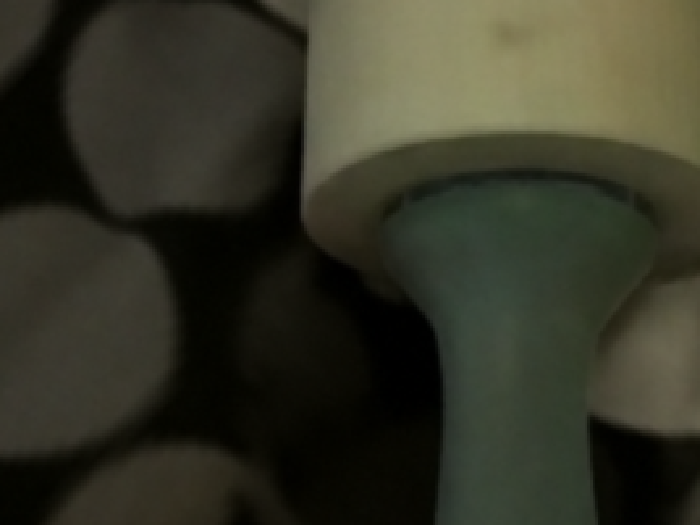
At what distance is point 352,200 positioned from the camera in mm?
206

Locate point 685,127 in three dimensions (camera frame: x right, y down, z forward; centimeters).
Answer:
(4.3, -1.8, 19.1)

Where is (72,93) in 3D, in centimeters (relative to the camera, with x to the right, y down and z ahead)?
(-4.0, -2.4, 22.1)

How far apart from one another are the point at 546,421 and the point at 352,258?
46 millimetres

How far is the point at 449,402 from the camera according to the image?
0.200 metres

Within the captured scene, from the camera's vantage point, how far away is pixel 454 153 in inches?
7.48

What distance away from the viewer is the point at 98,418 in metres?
0.203

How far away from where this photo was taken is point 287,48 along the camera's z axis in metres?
0.231

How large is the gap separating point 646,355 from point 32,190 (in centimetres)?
9.5

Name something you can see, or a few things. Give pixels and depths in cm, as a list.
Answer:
- lint roller (433, 164): 19.3 cm

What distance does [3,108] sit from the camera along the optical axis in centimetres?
22.3

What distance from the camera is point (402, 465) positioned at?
9.30 inches

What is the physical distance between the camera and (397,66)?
0.633ft

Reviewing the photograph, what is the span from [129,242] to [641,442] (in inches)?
3.15

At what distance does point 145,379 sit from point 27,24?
5.8 centimetres
